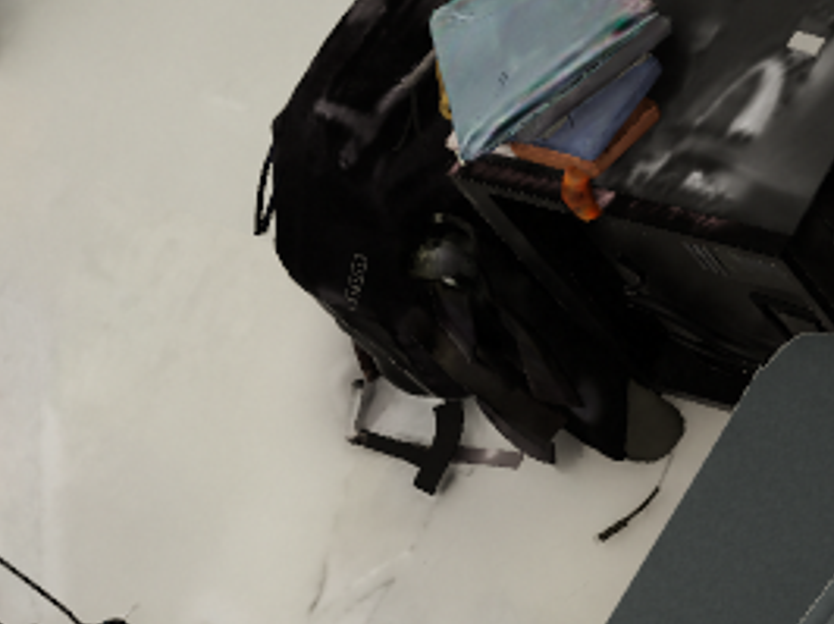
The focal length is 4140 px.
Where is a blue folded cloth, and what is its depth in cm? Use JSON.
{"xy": [591, 117], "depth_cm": 399.6}
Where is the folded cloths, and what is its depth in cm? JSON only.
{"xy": [493, 76], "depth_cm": 403.5}
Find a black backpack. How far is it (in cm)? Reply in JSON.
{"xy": [496, 312], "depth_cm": 428.2}
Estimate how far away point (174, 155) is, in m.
5.019
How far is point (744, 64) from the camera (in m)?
4.015
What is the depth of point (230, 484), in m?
4.703
